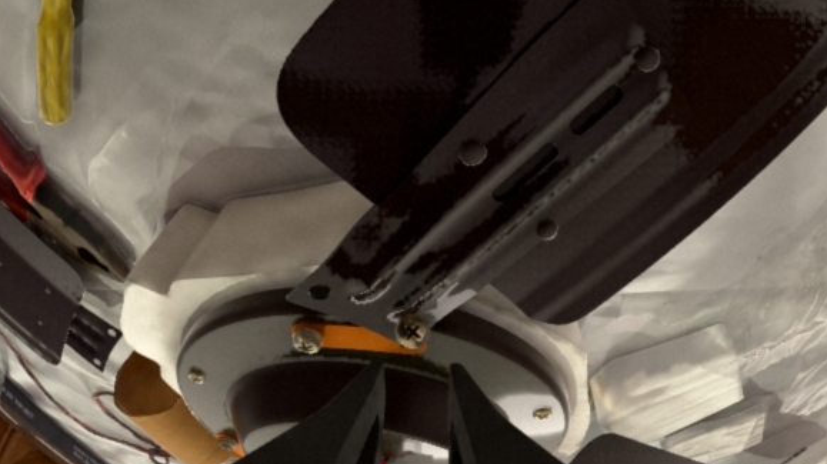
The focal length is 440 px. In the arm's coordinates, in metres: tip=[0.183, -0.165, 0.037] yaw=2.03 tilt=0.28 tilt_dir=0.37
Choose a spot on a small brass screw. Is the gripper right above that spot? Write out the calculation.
Small brass screw: at (409, 337)
Where the gripper would land: (419, 334)
Offset right in the image: about -0.003 m
Offset up in the image: about 0.004 m
Image right, in the arm's axes = (cos(yaw), sin(yaw)) = (cos(2.03), sin(2.03)) = (-0.443, 0.896)
Image up, in the arm's axes = (-sin(yaw), cos(yaw)) = (-0.896, -0.443)
Move = offset right * image right + offset up * image up = -0.003 * (-0.443, 0.896) + 0.004 * (-0.896, -0.443) = (-0.002, -0.004) m
New position = tip + move = (0.183, -0.165) + (-0.002, -0.004) = (0.181, -0.169) m
Length of the move = sqrt((-0.002)^2 + (-0.004)^2) = 0.004 m
Lined up (within 0.02 m)? 0.004 < 0.02, so yes
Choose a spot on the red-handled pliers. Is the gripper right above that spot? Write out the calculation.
Red-handled pliers: at (56, 222)
Where the gripper would land: (419, 334)
Offset right in the image: about -0.207 m
Offset up in the image: about -0.009 m (as if seen from straight overhead; perspective puts the point's pixel above the landing spot)
Image right, in the arm's axes = (cos(yaw), sin(yaw)) = (cos(2.03), sin(2.03)) = (-0.443, 0.896)
Image up, in the arm's axes = (-sin(yaw), cos(yaw)) = (-0.896, -0.443)
Move = offset right * image right + offset up * image up = -0.207 * (-0.443, 0.896) + (-0.009) * (-0.896, -0.443) = (0.100, -0.181) m
New position = tip + move = (0.183, -0.165) + (0.100, -0.181) = (0.283, -0.346) m
Length of the move = sqrt(0.100^2 + (-0.181)^2) = 0.207 m
Lined up (within 0.02 m)? 0.207 >= 0.02, so no
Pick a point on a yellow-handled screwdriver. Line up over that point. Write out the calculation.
Yellow-handled screwdriver: at (53, 20)
Where the gripper would land: (419, 334)
Offset right in the image: about -0.155 m
Offset up in the image: about 0.093 m
Image right, in the arm's axes = (cos(yaw), sin(yaw)) = (cos(2.03), sin(2.03)) = (-0.443, 0.896)
Image up, in the arm's axes = (-sin(yaw), cos(yaw)) = (-0.896, -0.443)
Move = offset right * image right + offset up * image up = -0.155 * (-0.443, 0.896) + 0.093 * (-0.896, -0.443) = (-0.015, -0.180) m
New position = tip + move = (0.183, -0.165) + (-0.015, -0.180) = (0.168, -0.345) m
Length of the move = sqrt((-0.015)^2 + (-0.180)^2) = 0.181 m
Already lined up (within 0.02 m)? 0.181 >= 0.02, so no
